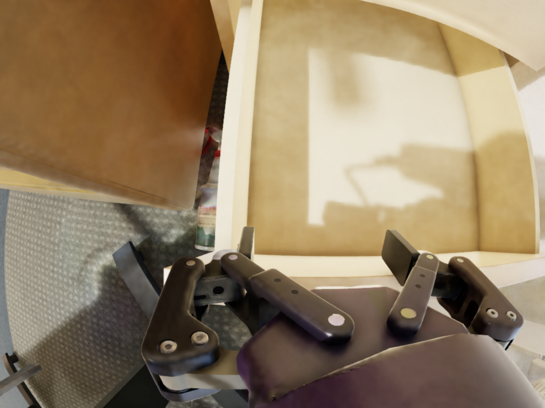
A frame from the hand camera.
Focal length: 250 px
(1) please estimate depth for the spot at pixel <496, 113>
(in inches) A rough figure will do. Answer in JSON.
Solution: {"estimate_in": 9}
(2) In this image, which is closer: the spot at pixel <141, 221> or the spot at pixel <158, 161>? Answer in JSON.
Solution: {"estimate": "spot at pixel <158, 161>"}
(3) what is distance of the spot at pixel <323, 264> to the camera
(in inches) A rough figure will do. Answer in JSON.
Solution: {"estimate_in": 8}
(4) closest to cam between the spot at pixel <86, 288> and the spot at pixel <274, 156>? Answer in JSON.
Solution: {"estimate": "spot at pixel <274, 156>"}
(5) What's the distance from my viewpoint to the spot at pixel <15, 94>? (in inches) A rough figure will do. Answer in JSON.
Solution: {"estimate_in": 4}
